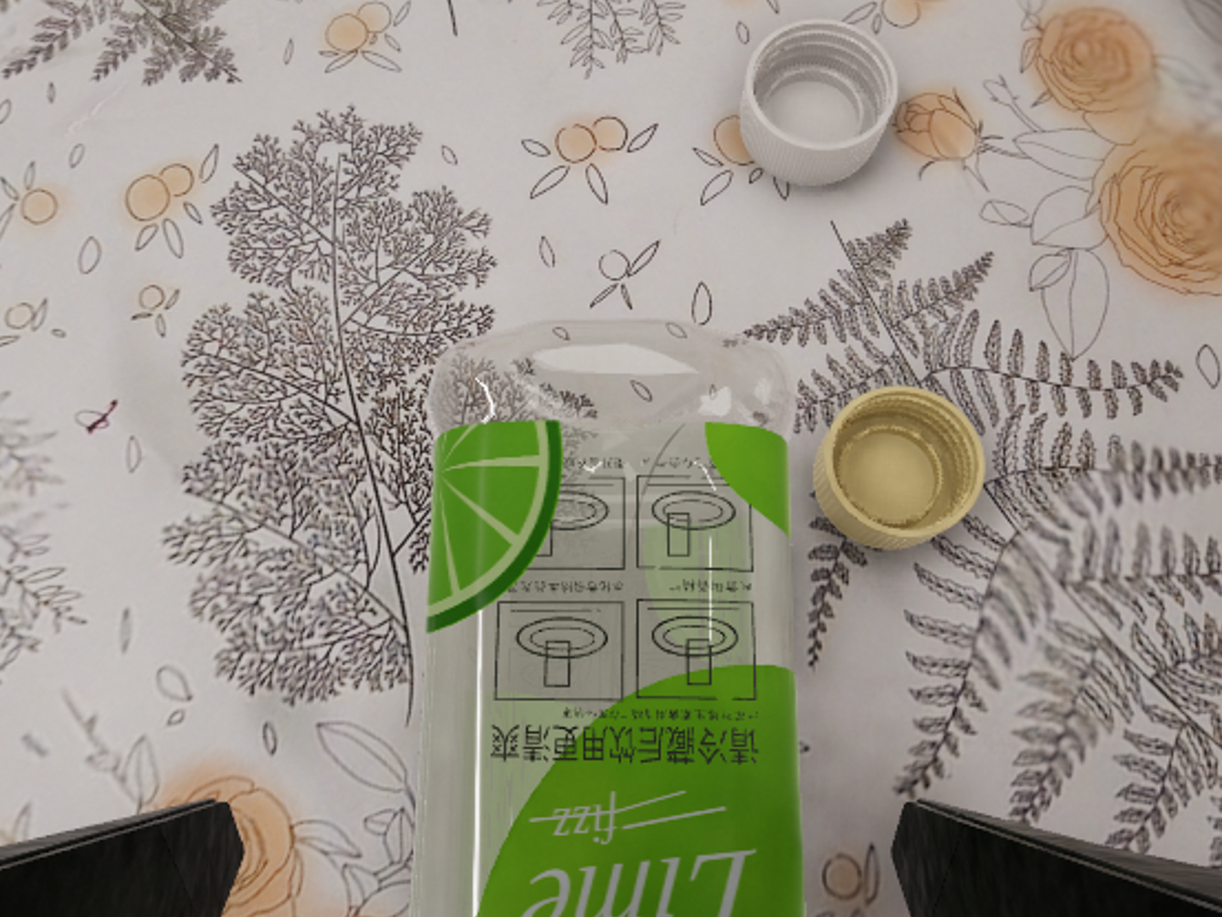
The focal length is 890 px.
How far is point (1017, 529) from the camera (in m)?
0.180
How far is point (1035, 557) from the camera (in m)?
0.179
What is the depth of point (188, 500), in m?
0.184
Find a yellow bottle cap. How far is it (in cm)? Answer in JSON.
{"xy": [873, 465], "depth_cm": 18.1}
